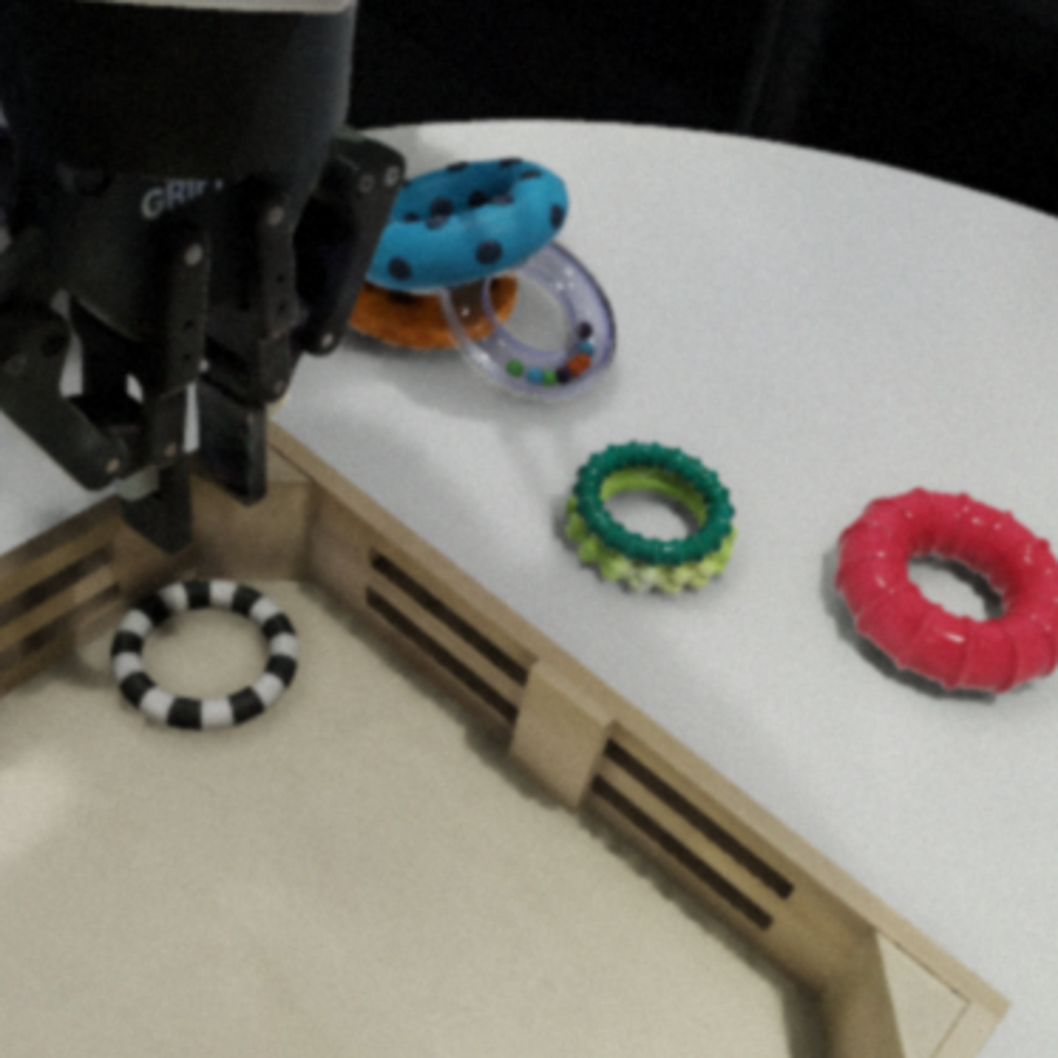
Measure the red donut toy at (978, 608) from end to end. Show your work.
Real size ≈ 9.3 cm
Endpoints: (862, 512), (1054, 671)
Size in the image = √((1054 − 862)² + (671 − 512)²) = 249 px
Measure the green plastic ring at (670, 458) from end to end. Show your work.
Real size ≈ 6.2 cm
Endpoints: (574, 485), (731, 524)
Size in the image = √((731 − 574)² + (524 − 485)²) = 162 px
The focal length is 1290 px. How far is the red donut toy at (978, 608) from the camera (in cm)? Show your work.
Distance from the camera = focal length × real size ÷ size in the image = 1290 × 9.3 ÷ 249 = 48.2 cm
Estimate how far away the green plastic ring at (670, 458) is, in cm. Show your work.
Distance from the camera = focal length × real size ÷ size in the image = 1290 × 6.2 ÷ 162 = 49.4 cm
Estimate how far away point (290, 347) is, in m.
0.354
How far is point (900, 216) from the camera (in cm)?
70.7
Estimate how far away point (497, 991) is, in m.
0.378
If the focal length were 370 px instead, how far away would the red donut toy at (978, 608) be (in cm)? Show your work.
Distance from the camera = focal length × real size ÷ size in the image = 370 × 9.3 ÷ 249 = 13.8 cm
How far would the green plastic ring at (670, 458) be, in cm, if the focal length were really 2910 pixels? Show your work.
Distance from the camera = focal length × real size ÷ size in the image = 2910 × 6.2 ÷ 162 = 111.4 cm
